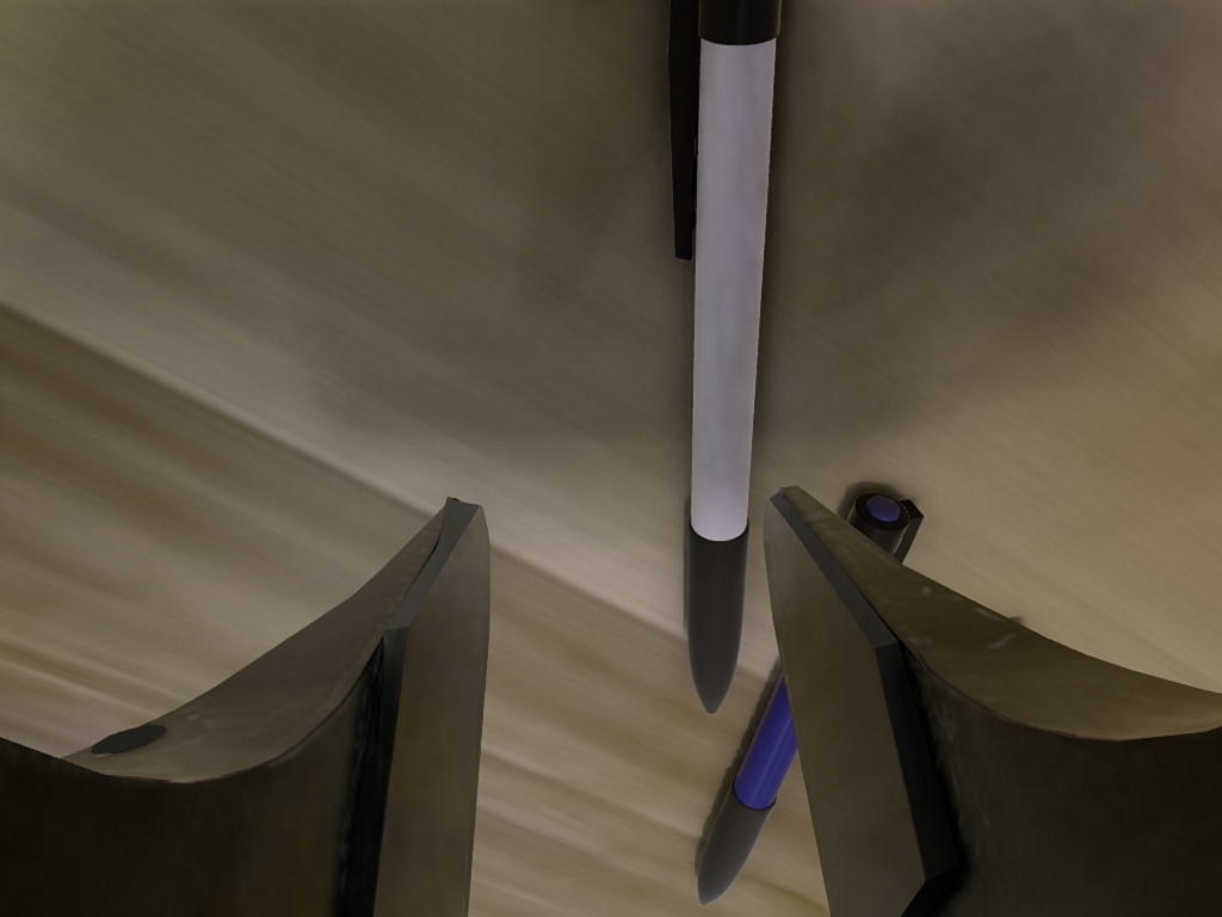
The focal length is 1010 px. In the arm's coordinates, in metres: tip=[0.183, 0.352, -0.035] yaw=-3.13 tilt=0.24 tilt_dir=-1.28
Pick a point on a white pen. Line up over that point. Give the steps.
White pen: pixel (732, 185)
Going straight down, the gripper lands at: (624, 371)
Error right in the picture ≈ 0.015 m
Error up in the picture ≈ 0.038 m
Picture right, in the arm's axes = (cos(yaw), sin(yaw)) = (cos(-3.13), sin(-3.13)) = (-1.000, -0.012)
Picture up, in the arm's axes = (-sin(yaw), cos(yaw)) = (0.012, -1.000)
Move = error right × picture right + error up × picture up = 0.015 × (-1.000, -0.012) + 0.038 × (0.012, -1.000) = (-0.015, -0.038) m
Target = tip + move = (0.183, 0.352) + (-0.015, -0.038) = (0.168, 0.314) m
Distance to move = √((-0.015)² + (-0.038)²) = 0.041 m
Lined up before moving (within 0.02 m)? 0.041 ≥ 0.02, so no
